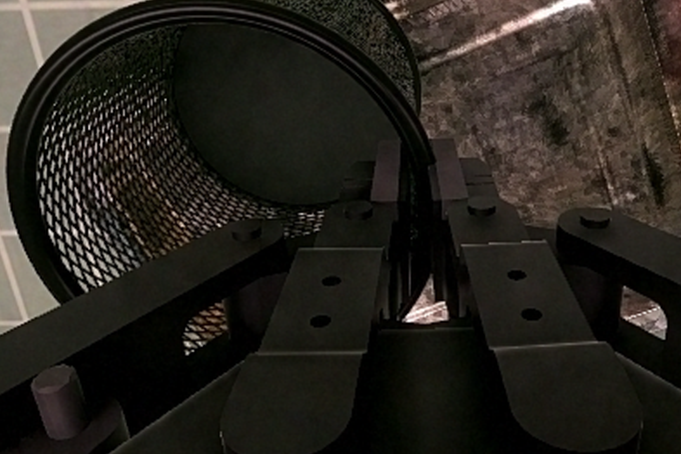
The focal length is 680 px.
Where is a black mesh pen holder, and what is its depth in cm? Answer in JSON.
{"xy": [311, 70], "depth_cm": 22.2}
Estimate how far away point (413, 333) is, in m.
0.087
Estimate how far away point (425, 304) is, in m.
0.318
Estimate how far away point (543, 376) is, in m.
0.066
